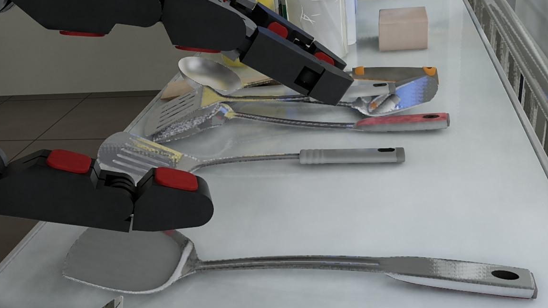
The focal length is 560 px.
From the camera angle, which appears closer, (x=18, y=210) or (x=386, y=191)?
(x=18, y=210)

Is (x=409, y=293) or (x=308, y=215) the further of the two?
(x=308, y=215)

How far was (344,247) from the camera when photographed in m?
0.47

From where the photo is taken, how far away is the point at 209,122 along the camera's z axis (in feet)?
2.19

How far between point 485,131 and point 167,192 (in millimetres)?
397

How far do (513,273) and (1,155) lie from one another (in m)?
0.37

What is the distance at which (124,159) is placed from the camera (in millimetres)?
601

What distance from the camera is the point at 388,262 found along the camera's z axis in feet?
1.36

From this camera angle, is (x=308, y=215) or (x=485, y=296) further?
(x=308, y=215)

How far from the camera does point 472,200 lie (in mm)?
507

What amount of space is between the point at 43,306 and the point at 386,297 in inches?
10.57

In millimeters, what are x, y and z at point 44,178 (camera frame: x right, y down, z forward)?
(-147, 15, 354)

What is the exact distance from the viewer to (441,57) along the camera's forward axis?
847 millimetres

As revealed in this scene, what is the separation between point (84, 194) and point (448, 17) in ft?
2.79

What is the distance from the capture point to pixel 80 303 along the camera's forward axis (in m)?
0.44

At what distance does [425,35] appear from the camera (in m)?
0.88

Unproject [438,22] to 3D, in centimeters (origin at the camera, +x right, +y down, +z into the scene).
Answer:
(29.9, -23.9, 101.2)
